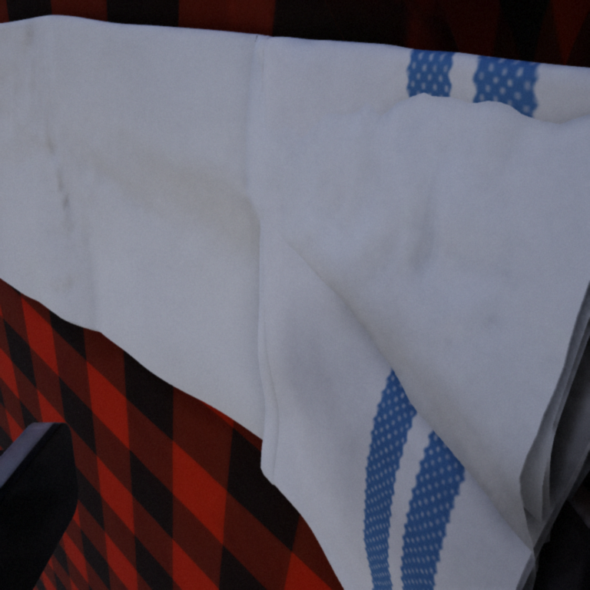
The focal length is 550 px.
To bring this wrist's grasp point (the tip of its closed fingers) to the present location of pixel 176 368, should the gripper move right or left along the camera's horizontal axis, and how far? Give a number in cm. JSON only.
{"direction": "left", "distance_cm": 4.6}

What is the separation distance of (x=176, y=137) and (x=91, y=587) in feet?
1.513

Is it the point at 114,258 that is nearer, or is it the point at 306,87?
the point at 306,87

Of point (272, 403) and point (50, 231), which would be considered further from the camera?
point (50, 231)

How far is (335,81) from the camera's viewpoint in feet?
0.333

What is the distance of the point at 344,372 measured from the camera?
121 millimetres

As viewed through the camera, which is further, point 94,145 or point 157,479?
point 157,479

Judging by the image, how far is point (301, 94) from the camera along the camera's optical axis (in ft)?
0.373

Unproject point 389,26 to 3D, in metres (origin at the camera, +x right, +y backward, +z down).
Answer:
(0.021, -0.122, -0.059)

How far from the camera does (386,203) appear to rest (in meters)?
0.091

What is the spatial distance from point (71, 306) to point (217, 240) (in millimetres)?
125

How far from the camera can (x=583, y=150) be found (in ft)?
0.204

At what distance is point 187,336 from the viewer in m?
0.212

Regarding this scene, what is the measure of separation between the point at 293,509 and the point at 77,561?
367 mm

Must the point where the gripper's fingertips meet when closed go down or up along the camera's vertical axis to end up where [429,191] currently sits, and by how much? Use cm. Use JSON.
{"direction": "up", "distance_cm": 4.6}

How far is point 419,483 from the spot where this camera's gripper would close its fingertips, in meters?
0.034

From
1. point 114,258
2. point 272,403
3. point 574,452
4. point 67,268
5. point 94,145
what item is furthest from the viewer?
point 67,268

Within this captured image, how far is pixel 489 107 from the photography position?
73 mm

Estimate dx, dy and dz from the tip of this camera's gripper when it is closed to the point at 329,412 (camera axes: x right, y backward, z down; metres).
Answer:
(0.010, -0.003, -0.003)

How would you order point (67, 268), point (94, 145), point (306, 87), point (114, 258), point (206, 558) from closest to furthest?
1. point (306, 87)
2. point (94, 145)
3. point (114, 258)
4. point (67, 268)
5. point (206, 558)

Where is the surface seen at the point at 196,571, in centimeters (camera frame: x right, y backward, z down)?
(-5.4, -30.4, 15.3)

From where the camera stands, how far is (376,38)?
0.125m

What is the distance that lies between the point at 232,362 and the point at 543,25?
0.553 feet

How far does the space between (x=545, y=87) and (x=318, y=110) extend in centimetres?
5.2

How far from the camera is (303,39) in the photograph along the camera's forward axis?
0.374 ft

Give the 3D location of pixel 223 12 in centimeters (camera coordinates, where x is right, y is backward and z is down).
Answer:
(-2.0, -15.4, -7.9)

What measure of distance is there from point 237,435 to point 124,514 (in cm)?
17.8
